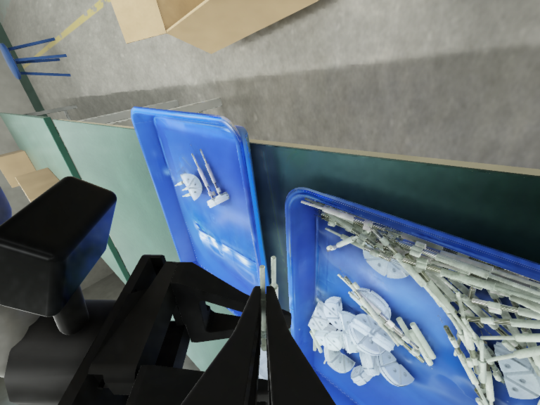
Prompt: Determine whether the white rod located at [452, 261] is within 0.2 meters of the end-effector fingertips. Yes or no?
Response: Yes

